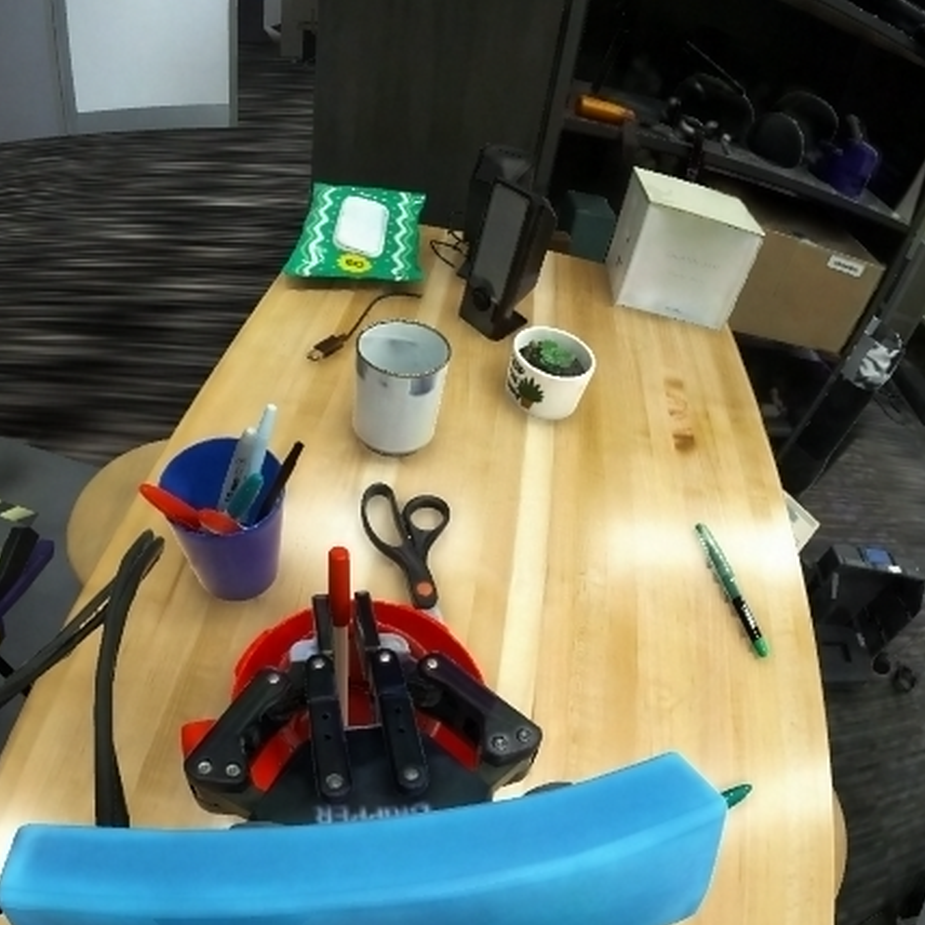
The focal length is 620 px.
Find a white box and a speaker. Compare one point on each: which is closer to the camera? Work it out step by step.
White box: pixel (653, 240), depth ~ 66.5 cm
Speaker: pixel (519, 256), depth ~ 58.4 cm
Compare the depths: 58.4 < 66.5
Closer: speaker
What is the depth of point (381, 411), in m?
0.486
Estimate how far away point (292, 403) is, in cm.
56.6
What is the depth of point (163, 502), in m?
0.335
